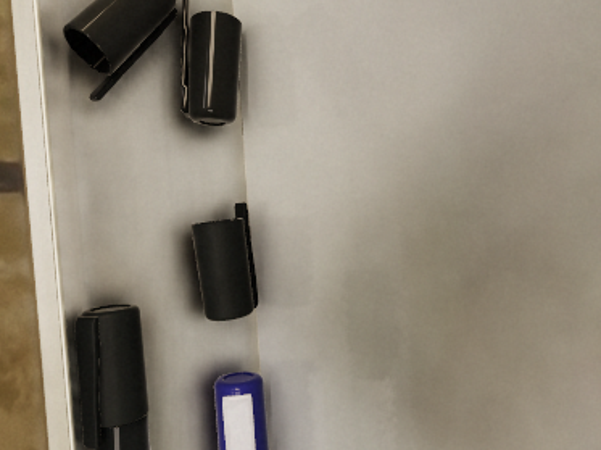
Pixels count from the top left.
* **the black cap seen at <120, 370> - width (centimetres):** 1.7
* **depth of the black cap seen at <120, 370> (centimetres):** 13.0
